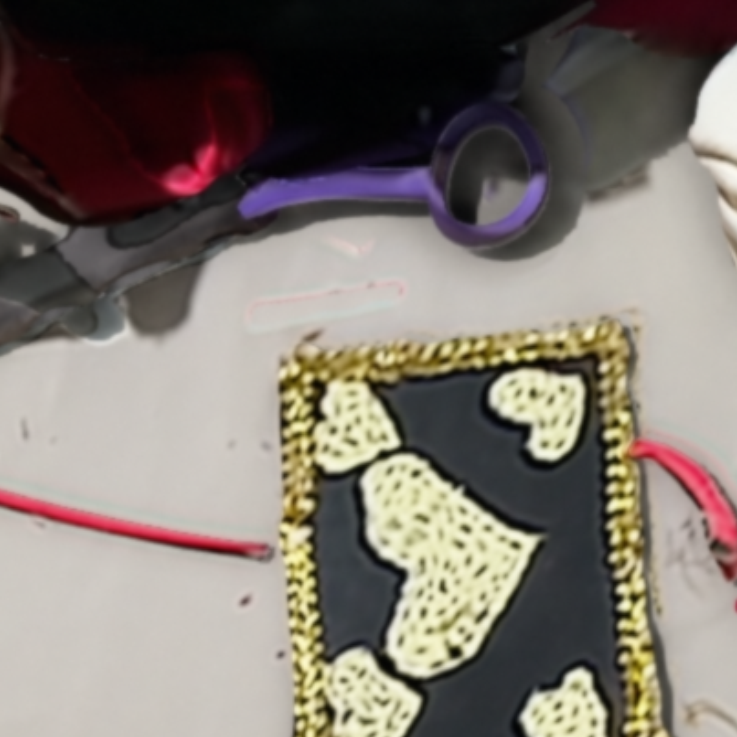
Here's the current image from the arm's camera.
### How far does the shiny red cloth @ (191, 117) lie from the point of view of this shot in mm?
358 millimetres

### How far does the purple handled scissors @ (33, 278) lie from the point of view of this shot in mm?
384 millimetres

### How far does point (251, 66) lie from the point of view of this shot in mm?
353 millimetres

